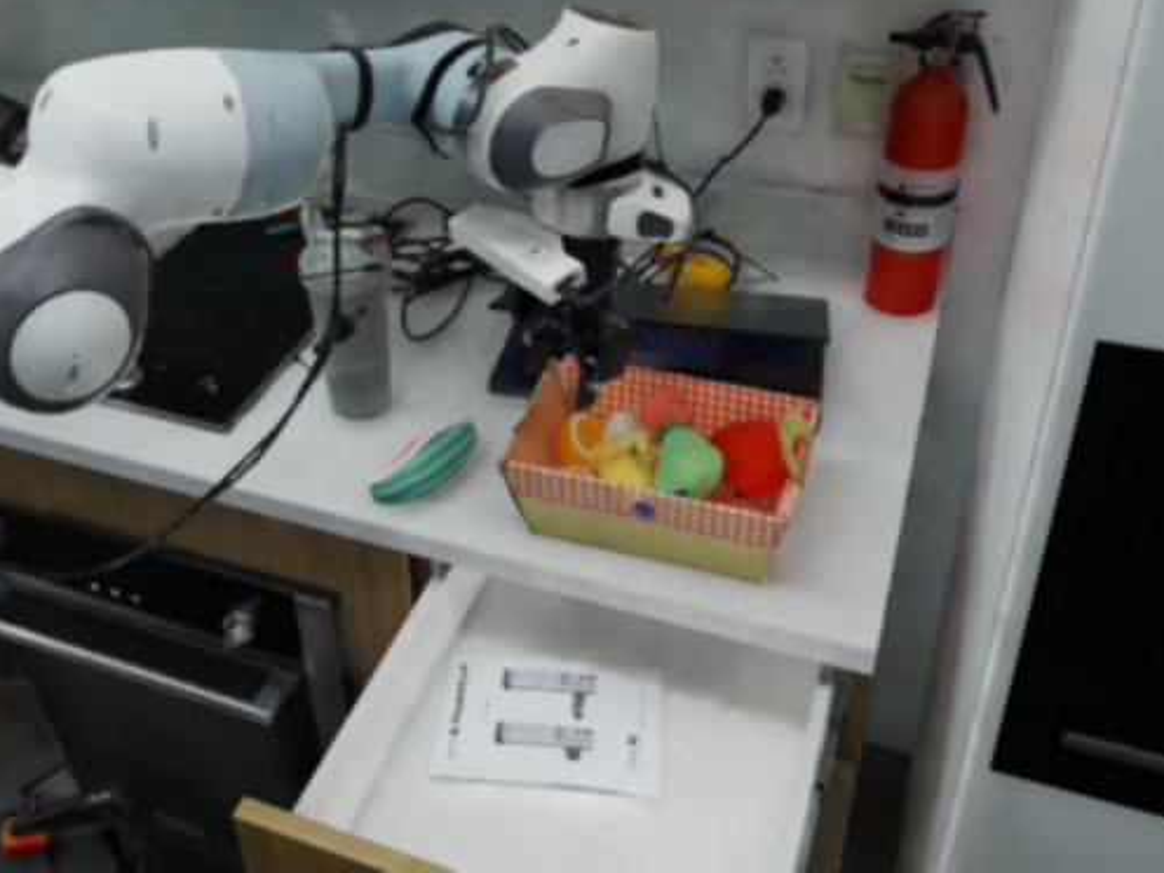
Let me know the depth of the red fire extinguisher. Answer in cm. A rough figure will do. Answer: Maybe 138 cm.
Kindly provide the distance between the green toy at 679,463 and the instruction booklet at 486,745. Answer in cm. A rough figure will do. Answer: Straight line: 33 cm.
Compute the real length of the instruction booklet. Answer in cm. A rough figure will do. Answer: It's about 21 cm long.
